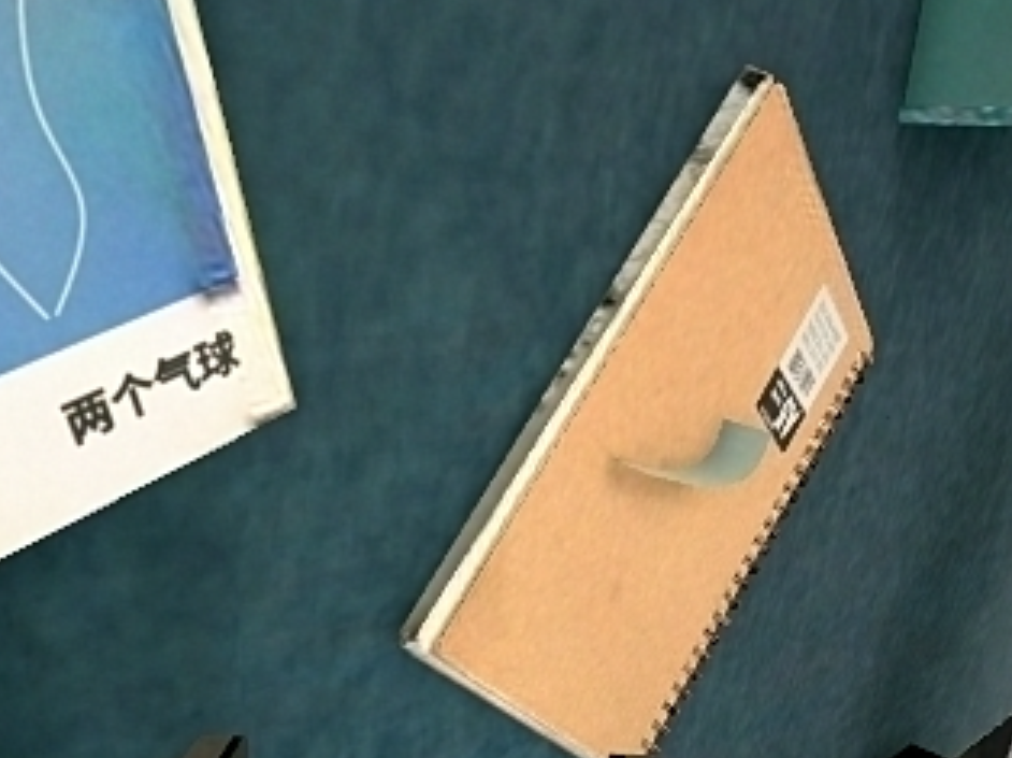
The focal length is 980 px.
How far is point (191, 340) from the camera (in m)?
0.21
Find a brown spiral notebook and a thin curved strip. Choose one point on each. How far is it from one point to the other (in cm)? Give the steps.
Brown spiral notebook: pixel (768, 295), depth ≈ 34.5 cm
Thin curved strip: pixel (729, 469), depth ≈ 34.0 cm
Offset across the image ≈ 6.3 cm
Depth offset = 34.5 - 34.0 = 0.5 cm
Distance = sqrt(offset across the image^2 + depth offset^2) = sqrt(6.3^2 + 0.5^2) = 6.3 cm
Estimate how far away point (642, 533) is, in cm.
33.7
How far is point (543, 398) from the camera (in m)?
0.29
